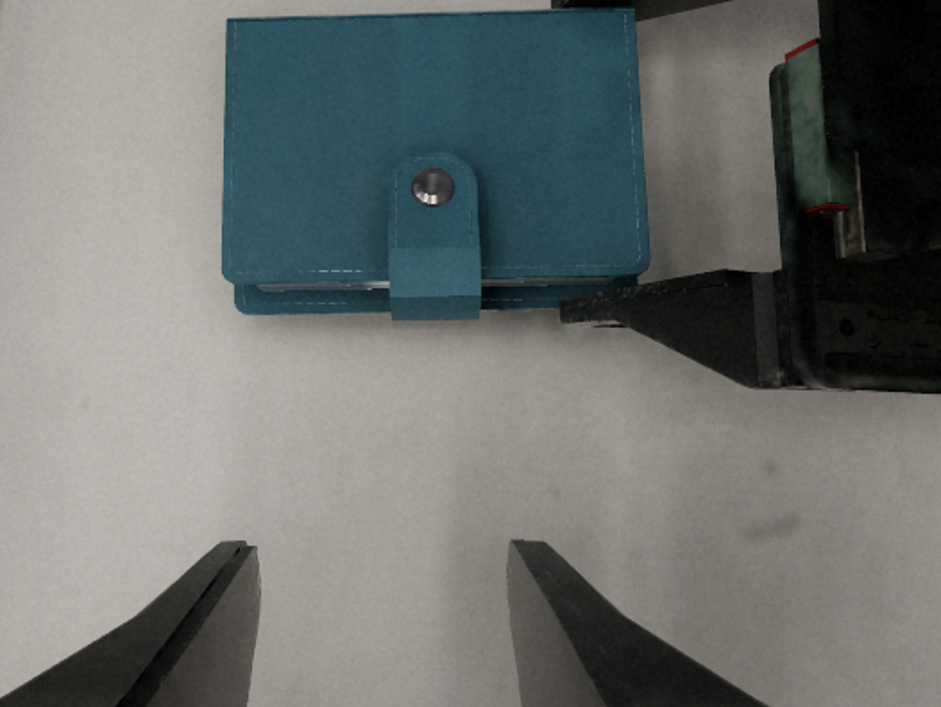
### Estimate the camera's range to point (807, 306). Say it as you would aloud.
One hundred sixty-one millimetres.

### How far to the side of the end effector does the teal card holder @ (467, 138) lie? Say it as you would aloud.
Twenty-one millimetres right.

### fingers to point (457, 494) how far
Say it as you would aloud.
One hundred nineteen millimetres.

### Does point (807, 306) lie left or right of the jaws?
Right.

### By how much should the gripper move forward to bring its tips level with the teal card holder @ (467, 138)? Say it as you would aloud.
One hundred twenty millimetres.

